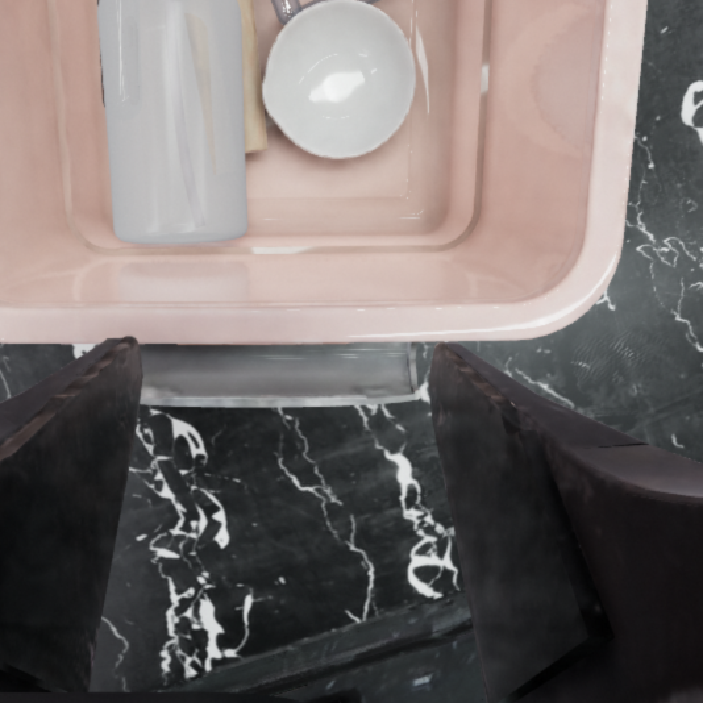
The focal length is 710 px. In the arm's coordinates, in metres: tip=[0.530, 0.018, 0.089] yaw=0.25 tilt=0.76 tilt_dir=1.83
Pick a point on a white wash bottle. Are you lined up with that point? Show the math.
White wash bottle: pixel (158, 198)
Spot straight below the gripper: (291, 258)
Gap right in the image ≈ -0.053 m
Gap up in the image ≈ 0.027 m
Image right, in the arm's axes = (cos(yaw), sin(yaw)) = (cos(0.25), sin(0.25)) = (0.969, 0.247)
Image up, in the arm's axes = (-sin(yaw), cos(yaw)) = (-0.247, 0.969)
Move = gap right × image right + gap up × image up = -0.053 × (0.969, 0.247) + 0.027 × (-0.247, 0.969) = (-0.058, 0.013) m
Goal = tip + move = (0.530, 0.018) + (-0.058, 0.013) = (0.472, 0.031) m
Length of the move = √((-0.058)² + 0.013²) = 0.059 m
Lined up (within 0.02 m)? 0.059 ≥ 0.02, so no
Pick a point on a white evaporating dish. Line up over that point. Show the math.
White evaporating dish: pixel (332, 90)
Spot straight below the gripper: (291, 258)
Gap right in the image ≈ 0.020 m
Gap up in the image ≈ 0.074 m
Image right, in the arm's axes = (cos(yaw), sin(yaw)) = (cos(0.25), sin(0.25)) = (0.969, 0.247)
Image up, in the arm's axes = (-sin(yaw), cos(yaw)) = (-0.247, 0.969)
Move = gap right × image right + gap up × image up = 0.020 × (0.969, 0.247) + 0.074 × (-0.247, 0.969) = (0.001, 0.077) m
Goal = tip + move = (0.530, 0.018) + (0.001, 0.077) = (0.531, 0.095) m
Length of the move = √(0.001² + 0.077²) = 0.077 m
Already lined up (within 0.02 m)? 0.077 ≥ 0.02, so no
